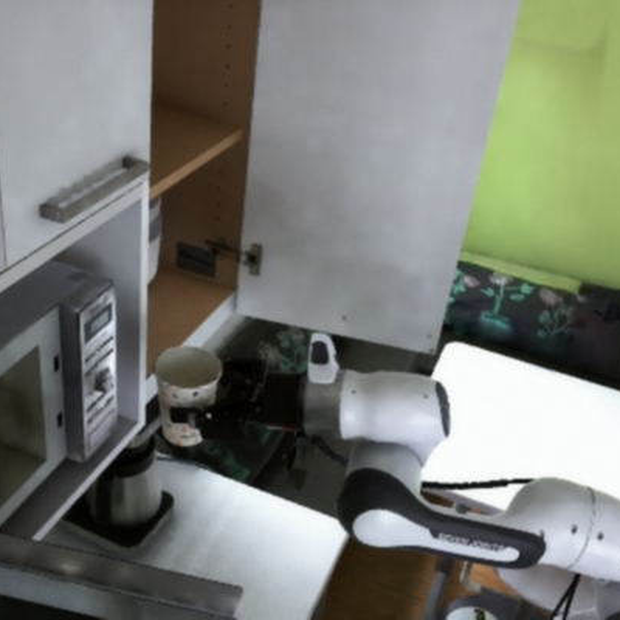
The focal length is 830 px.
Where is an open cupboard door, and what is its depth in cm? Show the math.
Pixel: (382, 208)
Opposite edges: (251, 130), (478, 178)
Apparent size = √((478 − 251)² + (178 − 130)²) = 232 px
True size ≈ 39.1 cm
Depth = focal length × true size ÷ apparent size = 830 × 39.1 ÷ 232 = 139.9 cm
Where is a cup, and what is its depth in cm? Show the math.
Pixel: (189, 375)
Opposite edges: (168, 440), (192, 347)
Apparent size = √((192 − 168)² + (440 − 347)²) = 96 px
True size ≈ 12.7 cm
Depth = focal length × true size ÷ apparent size = 830 × 12.7 ÷ 96 = 109.8 cm
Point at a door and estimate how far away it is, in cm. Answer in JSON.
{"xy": [79, 103], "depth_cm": 88.9}
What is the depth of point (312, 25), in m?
1.30
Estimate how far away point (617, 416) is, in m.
2.62
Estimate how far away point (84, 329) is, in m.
1.07
